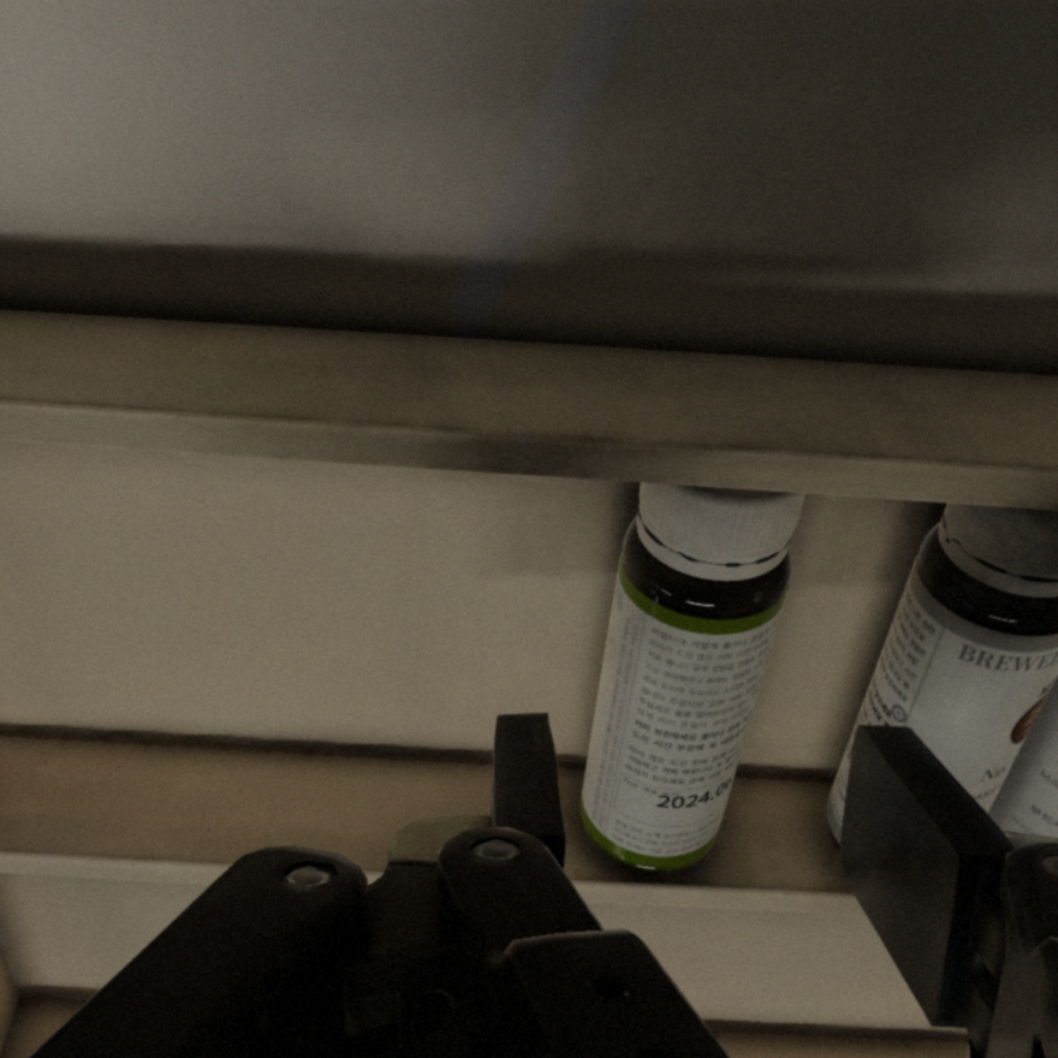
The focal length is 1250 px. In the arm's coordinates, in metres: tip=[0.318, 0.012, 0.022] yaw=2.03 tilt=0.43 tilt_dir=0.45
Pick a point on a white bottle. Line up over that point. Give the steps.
White bottle: at (661, 721)
Where the gripper would land: (681, 712)
Error right in the image ≈ -0.003 m
Error up in the image ≈ -0.003 m
Image right, in the arm's axes = (cos(yaw), sin(yaw)) = (cos(2.03), sin(2.03)) = (-0.443, 0.896)
Image up, in the arm's axes = (-sin(yaw), cos(yaw)) = (-0.896, -0.443)
Move = error right × image right + error up × image up = -0.003 × (-0.443, 0.896) + (-0.003) × (-0.896, -0.443) = (0.004, -0.001) m
Target = tip + move = (0.318, 0.012) + (0.004, -0.001) = (0.322, 0.011) m
Length of the move = √(0.004² + (-0.001)²) = 0.004 m
Lined up before moving (within 0.02 m)? 0.004 < 0.02, so yes
